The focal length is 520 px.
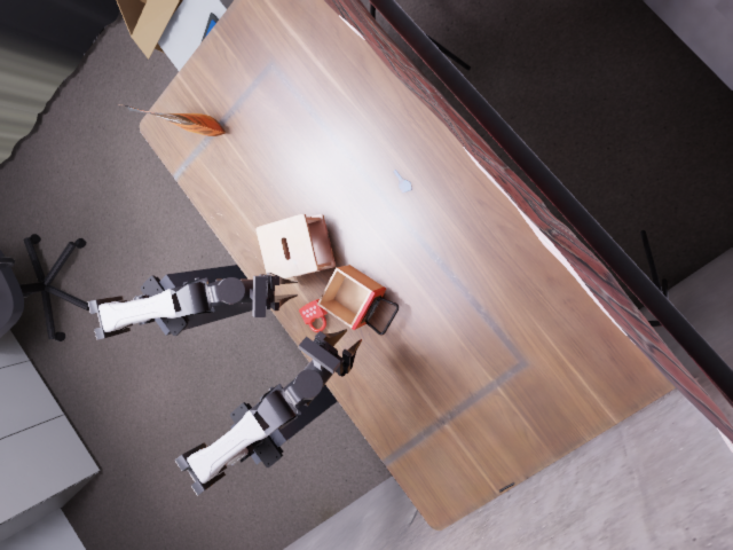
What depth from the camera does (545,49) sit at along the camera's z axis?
1959mm

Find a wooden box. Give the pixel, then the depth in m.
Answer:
(313, 253), 1.309 m

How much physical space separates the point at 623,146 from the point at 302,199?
1241mm

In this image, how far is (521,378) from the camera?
49.59 inches

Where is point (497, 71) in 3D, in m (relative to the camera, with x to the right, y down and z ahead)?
(0.515, -0.798, 2.030)

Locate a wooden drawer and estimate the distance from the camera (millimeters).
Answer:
(346, 288), 1404 millimeters

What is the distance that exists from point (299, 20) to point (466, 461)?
1239 mm

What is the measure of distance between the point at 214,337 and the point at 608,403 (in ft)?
6.523

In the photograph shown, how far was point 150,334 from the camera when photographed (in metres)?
2.817

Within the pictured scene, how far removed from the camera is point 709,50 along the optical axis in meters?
1.686

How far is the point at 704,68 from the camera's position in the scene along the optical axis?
1.782 m

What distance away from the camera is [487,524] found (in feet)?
3.978

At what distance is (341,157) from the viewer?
137.4 centimetres

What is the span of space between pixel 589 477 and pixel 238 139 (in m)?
1.228

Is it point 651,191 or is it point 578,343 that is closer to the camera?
point 578,343

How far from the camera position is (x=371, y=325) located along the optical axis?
4.404 ft

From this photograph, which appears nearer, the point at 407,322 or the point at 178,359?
the point at 407,322

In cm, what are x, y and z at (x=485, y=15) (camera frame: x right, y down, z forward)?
(46.5, -101.7, 202.6)

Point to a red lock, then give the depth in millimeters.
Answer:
[308, 312], 1426 millimeters

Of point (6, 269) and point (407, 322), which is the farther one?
point (6, 269)
